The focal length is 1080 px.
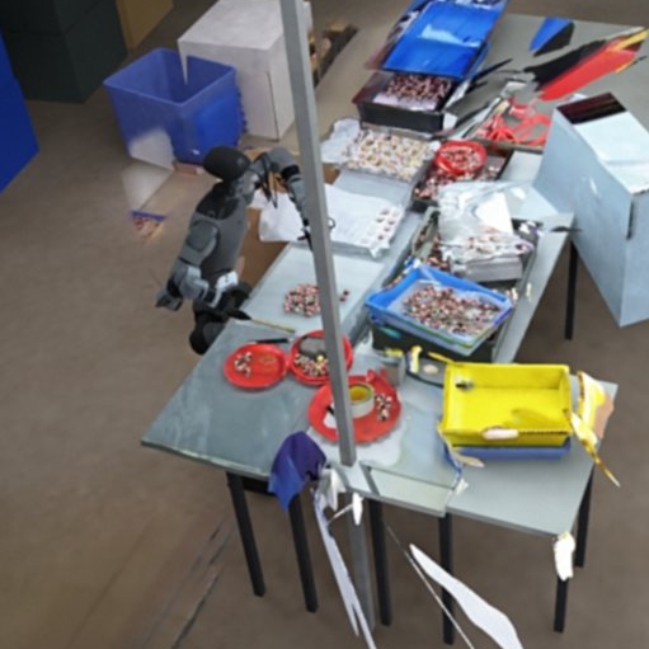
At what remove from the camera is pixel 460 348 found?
294.2 centimetres

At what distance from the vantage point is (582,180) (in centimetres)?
350.9

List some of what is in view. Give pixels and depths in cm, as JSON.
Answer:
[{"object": "crumpled packaging", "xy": [451, 222], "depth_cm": 329.1}, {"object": "blue tray", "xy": [457, 329], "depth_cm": 301.8}, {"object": "yellow tray", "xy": [517, 395], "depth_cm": 291.9}, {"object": "blue lid", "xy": [438, 23], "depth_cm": 455.5}, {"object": "red plate", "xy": [269, 363], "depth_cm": 319.1}]

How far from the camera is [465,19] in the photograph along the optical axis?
4.562m

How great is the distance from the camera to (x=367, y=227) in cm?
363.0

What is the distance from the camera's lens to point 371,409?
2957mm

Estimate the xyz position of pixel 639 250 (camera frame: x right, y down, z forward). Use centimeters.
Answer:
(98.8, -23.2, 335.1)

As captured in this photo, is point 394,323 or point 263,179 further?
point 263,179

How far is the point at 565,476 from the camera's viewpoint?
2.745 metres

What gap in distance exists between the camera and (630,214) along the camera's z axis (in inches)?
127.86

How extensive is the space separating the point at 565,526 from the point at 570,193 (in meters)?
1.390

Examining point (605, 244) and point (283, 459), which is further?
point (605, 244)

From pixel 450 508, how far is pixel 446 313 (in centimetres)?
59.2

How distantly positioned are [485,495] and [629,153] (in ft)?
4.189

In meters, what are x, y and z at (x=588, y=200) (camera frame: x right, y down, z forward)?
(0.863, -0.407, 3.501)

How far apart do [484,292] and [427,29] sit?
6.018 ft

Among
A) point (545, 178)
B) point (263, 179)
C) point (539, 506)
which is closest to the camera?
point (539, 506)

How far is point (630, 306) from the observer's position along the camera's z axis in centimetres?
348.7
